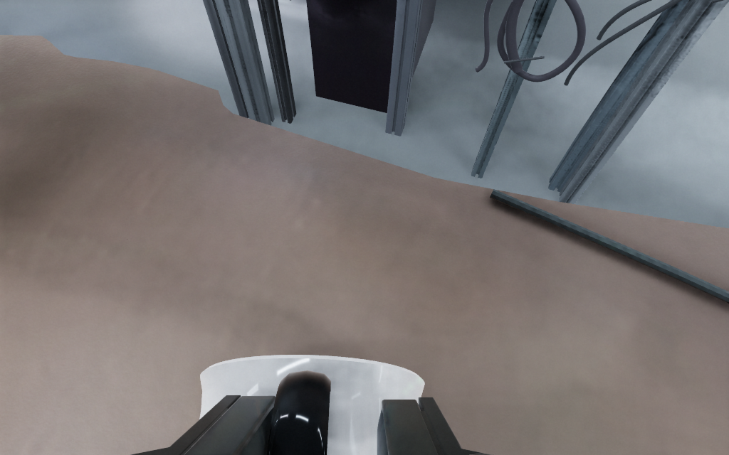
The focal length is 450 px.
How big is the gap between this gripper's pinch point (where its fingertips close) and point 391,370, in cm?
3.5

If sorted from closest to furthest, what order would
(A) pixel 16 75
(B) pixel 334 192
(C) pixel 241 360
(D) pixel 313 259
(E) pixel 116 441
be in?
(C) pixel 241 360
(E) pixel 116 441
(D) pixel 313 259
(B) pixel 334 192
(A) pixel 16 75

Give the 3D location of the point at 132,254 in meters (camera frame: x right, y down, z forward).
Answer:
(-0.138, 0.016, 0.269)

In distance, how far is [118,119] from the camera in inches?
12.62

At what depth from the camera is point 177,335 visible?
24.6 cm

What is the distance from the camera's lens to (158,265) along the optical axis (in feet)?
0.873

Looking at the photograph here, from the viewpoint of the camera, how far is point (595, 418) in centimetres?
22.9

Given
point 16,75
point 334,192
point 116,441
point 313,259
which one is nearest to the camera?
point 116,441

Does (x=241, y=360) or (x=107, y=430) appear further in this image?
(x=107, y=430)

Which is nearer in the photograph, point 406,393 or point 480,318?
point 406,393

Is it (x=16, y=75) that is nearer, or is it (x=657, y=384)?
(x=657, y=384)

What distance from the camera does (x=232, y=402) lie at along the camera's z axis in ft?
0.426

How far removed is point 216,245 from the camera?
27.3cm

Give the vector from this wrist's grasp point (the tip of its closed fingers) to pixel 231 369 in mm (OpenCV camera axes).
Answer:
(-36, -11, 23)

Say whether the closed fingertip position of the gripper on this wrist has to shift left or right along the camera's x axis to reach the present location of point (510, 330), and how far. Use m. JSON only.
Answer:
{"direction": "right", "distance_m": 0.091}

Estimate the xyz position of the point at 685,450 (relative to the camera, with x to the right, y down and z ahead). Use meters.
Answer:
(0.157, 0.109, 0.222)

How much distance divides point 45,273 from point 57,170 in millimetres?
75

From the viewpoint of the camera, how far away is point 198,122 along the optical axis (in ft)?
1.051

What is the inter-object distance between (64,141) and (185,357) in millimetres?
183

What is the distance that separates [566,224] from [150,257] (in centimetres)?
25.0

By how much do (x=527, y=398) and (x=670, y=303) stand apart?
0.105m

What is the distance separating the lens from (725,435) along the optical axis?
0.741 ft

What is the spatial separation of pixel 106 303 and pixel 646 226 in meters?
0.325

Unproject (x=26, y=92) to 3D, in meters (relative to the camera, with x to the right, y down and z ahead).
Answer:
(-0.247, -0.099, 0.332)

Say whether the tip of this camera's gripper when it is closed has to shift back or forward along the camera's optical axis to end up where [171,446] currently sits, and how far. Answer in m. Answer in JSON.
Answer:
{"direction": "back", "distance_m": 0.039}

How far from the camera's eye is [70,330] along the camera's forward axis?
24.7 centimetres

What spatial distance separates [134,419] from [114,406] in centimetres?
1.3
